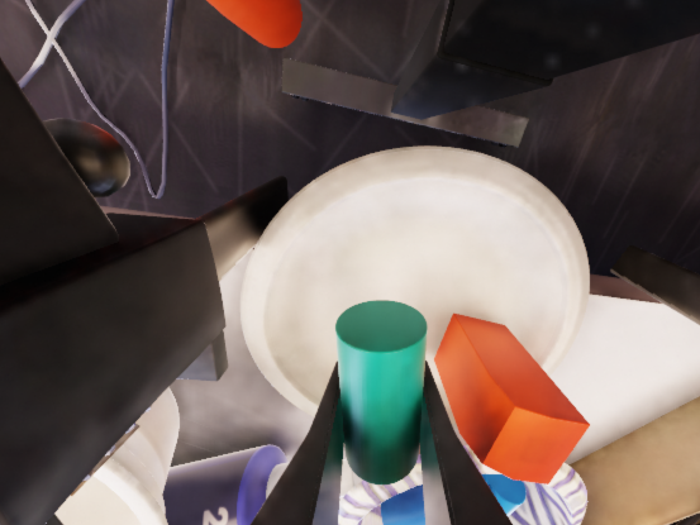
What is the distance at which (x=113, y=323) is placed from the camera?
4.5 centimetres

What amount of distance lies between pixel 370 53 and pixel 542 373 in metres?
0.832

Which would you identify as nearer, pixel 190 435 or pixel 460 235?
pixel 460 235

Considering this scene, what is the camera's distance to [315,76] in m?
0.677

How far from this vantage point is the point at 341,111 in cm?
77.5

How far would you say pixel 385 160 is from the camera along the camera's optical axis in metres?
0.096

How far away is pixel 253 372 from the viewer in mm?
164

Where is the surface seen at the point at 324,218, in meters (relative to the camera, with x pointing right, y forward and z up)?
(-0.008, 0.110, 0.017)

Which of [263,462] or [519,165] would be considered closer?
[263,462]

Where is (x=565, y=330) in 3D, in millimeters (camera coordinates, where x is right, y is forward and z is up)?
(101, 119, -32)

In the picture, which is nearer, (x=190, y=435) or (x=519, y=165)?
(x=190, y=435)

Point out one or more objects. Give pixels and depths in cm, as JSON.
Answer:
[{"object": "red block", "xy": [520, 445], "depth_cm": 8.5}, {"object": "green block", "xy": [370, 376], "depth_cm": 8.1}]

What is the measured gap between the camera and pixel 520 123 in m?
0.664

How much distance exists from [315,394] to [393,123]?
782mm

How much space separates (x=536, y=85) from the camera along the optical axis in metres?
0.181

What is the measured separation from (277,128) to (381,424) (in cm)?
85.3

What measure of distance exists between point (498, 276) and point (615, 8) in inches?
4.03

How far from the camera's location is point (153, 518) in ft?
0.379
